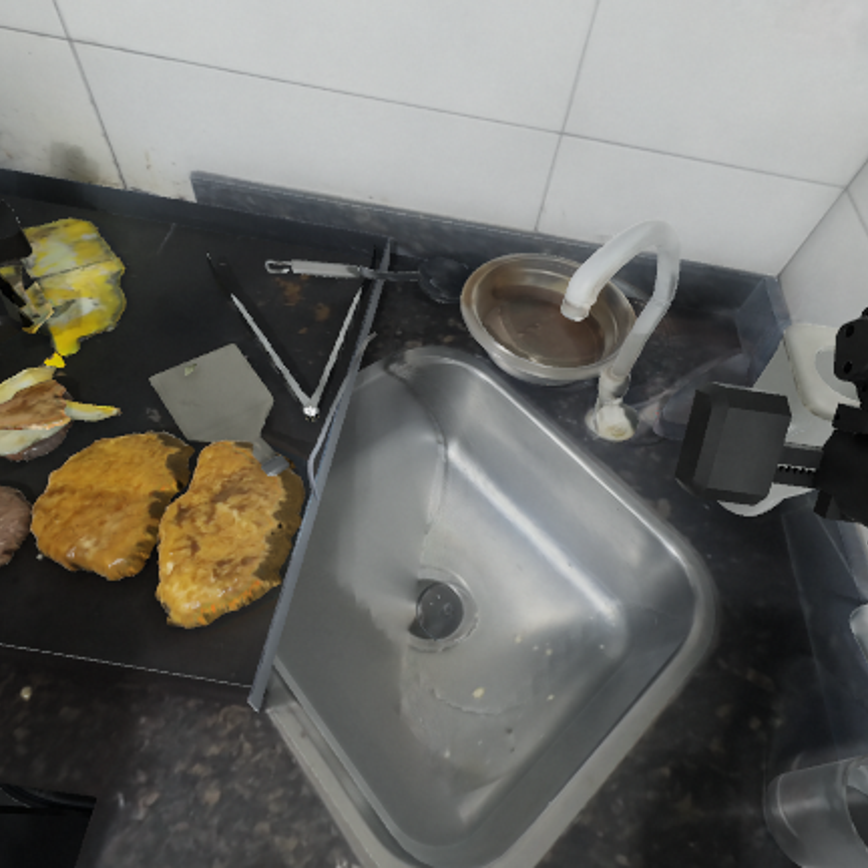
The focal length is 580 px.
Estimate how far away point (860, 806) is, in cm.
49.4
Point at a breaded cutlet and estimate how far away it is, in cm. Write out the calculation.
Pixel: (220, 553)
Endpoints: (195, 626), (253, 456)
Apparent span = sqrt((253 - 195)^2 + (626 - 456)^2) = 180 px
Physical span: about 16.8 cm
Depth = focal length * physical span / apparent span = 580 * 16.8 / 180 = 54.1 cm
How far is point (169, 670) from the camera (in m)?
0.507
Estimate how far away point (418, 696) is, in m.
0.691
